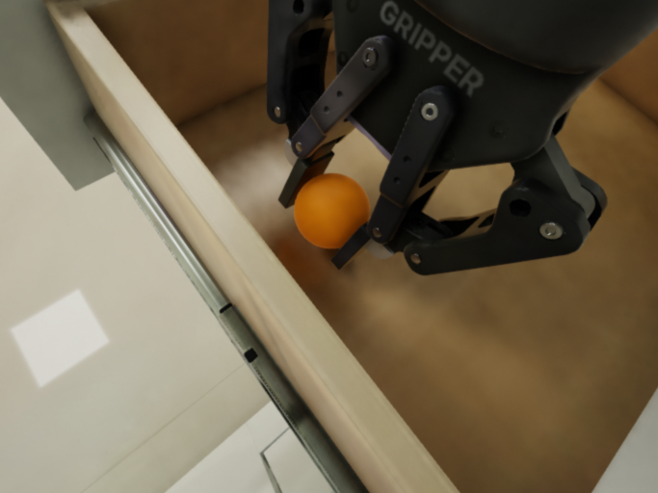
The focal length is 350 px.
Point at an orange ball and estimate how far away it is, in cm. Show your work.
Location: (327, 210)
Endpoints: (303, 235), (357, 182)
Span in pixels = sqrt((357 - 303)^2 + (235 - 182)^2) = 76 px
True span ≈ 3.8 cm
Distance = focal length * true span / span in pixels = 350 * 3.8 / 76 = 17.5 cm
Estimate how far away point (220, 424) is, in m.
0.78
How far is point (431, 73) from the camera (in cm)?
10.6
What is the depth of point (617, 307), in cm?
22.4
